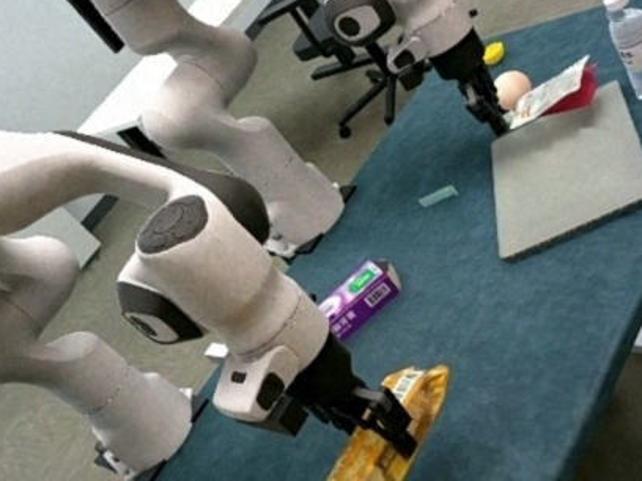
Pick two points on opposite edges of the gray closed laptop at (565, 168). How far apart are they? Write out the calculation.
Real span ≈ 20.9 cm
Edge pixels: (495, 199), (638, 137)
Span in pixels = √((638 − 495)² + (199 − 137)²) = 156 px
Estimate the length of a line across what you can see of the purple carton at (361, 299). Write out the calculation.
Real span ≈ 7.0 cm
Edge pixels: (346, 281), (375, 314)
Span in pixels = √((375 − 346)² + (314 − 281)²) = 44 px
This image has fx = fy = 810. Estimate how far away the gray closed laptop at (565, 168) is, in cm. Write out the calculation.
Distance from the camera = focal length × real span ÷ span in pixels = 810 × 20.9 ÷ 156 = 108.5 cm
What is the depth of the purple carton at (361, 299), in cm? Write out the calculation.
Distance from the camera = focal length × real span ÷ span in pixels = 810 × 7.0 ÷ 44 = 128.9 cm
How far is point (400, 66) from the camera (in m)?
1.159
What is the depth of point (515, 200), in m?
1.166
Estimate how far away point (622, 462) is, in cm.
166.0
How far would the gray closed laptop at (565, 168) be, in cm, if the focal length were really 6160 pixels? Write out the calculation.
Distance from the camera = focal length × real span ÷ span in pixels = 6160 × 20.9 ÷ 156 = 825.3 cm
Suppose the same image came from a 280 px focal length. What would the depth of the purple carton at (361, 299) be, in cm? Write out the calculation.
Distance from the camera = focal length × real span ÷ span in pixels = 280 × 7.0 ÷ 44 = 44.5 cm
